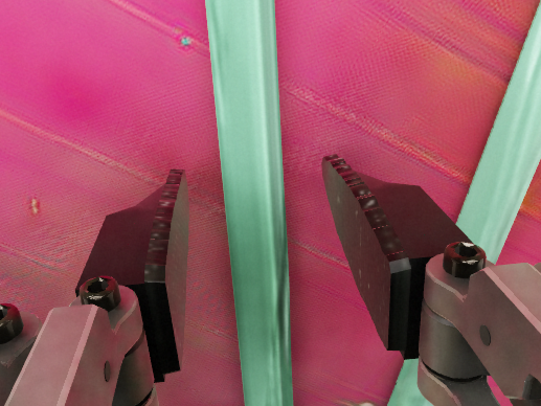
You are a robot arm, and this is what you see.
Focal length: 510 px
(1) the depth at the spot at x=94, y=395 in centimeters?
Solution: It's 5.5 cm away.
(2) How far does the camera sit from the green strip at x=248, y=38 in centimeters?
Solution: 12.7 cm or so.
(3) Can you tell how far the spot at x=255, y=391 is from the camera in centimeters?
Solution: 17.6 cm.
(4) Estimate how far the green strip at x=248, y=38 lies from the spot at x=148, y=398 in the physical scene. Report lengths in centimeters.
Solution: 8.7 cm or so.
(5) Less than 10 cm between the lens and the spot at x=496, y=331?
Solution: yes
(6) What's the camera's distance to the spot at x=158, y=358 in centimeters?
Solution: 8.4 cm, roughly.
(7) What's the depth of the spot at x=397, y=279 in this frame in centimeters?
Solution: The depth is 8.1 cm.
